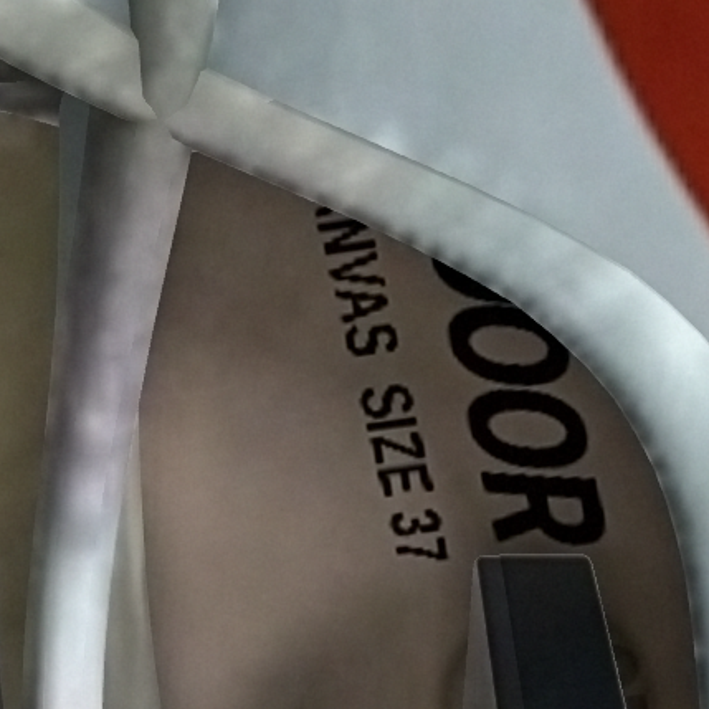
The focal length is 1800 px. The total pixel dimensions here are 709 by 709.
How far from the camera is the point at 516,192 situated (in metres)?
0.099

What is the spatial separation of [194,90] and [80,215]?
0.012 metres

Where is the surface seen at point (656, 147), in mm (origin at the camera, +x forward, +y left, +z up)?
(103, -17, 11)

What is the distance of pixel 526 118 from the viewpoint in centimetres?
9.9

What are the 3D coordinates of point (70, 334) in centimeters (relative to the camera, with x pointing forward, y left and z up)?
(10.4, 1.6, 0.1)

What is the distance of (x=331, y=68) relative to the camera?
0.311 feet

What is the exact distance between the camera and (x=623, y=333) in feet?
0.332

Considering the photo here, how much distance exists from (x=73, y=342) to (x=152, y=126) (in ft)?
0.054

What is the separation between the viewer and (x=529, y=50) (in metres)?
0.099

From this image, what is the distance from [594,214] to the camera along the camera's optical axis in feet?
0.331

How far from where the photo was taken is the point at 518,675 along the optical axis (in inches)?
3.71

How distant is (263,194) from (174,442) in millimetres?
21

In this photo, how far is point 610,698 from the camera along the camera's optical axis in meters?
0.093

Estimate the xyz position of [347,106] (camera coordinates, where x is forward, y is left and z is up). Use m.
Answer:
(0.095, 0.000, 0.013)

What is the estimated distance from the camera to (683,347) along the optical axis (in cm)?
10.3
